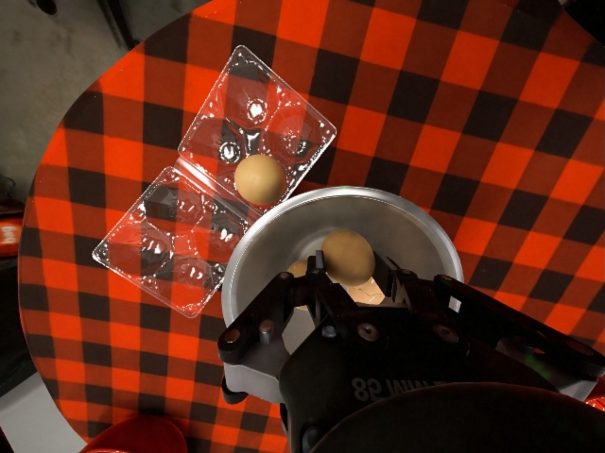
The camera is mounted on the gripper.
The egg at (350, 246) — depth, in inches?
5.4 inches
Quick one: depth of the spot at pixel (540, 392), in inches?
1.2 inches
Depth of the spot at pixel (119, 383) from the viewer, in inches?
10.8 inches
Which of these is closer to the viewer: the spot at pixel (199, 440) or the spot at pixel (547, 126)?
the spot at pixel (547, 126)
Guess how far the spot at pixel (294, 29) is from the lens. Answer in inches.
6.6 inches
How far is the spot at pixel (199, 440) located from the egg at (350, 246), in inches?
16.8 inches
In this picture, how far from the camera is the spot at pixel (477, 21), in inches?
6.5 inches
